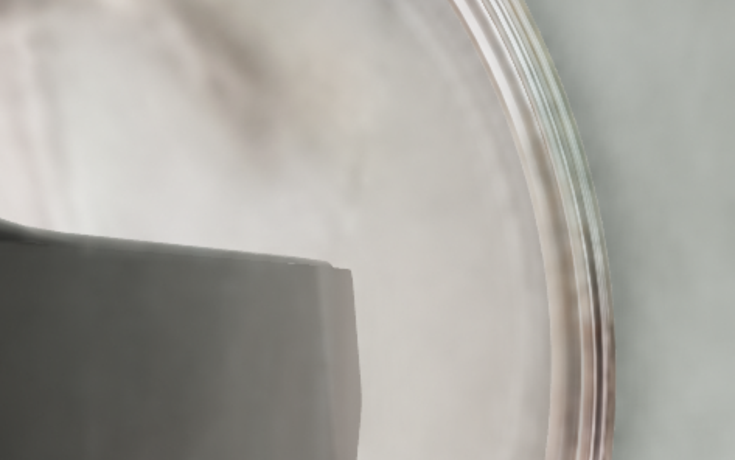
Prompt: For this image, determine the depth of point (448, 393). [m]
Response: 0.148m

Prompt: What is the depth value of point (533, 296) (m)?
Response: 0.145m

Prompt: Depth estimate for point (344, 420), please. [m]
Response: 0.103m

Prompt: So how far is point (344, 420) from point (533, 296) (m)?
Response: 0.046m

